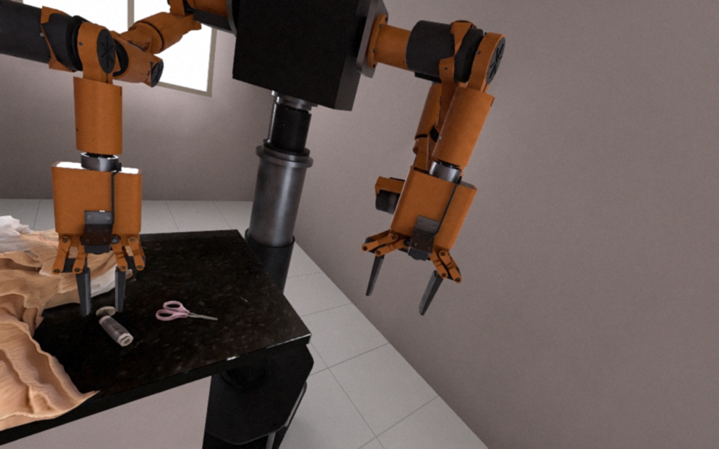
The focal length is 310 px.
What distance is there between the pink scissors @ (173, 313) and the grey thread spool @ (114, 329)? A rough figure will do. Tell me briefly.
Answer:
3 inches
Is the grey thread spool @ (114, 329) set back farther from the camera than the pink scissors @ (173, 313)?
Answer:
no
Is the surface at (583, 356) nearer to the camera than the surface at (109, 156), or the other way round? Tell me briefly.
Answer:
The surface at (109, 156), by the look of it.
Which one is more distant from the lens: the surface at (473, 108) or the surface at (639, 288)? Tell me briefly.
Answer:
The surface at (639, 288) lies farther out.
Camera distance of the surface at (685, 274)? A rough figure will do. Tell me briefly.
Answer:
Depth: 42 inches.
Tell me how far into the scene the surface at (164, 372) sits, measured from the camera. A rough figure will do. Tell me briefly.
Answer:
Around 16 inches.
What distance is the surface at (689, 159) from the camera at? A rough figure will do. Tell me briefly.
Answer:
Approximately 41 inches.
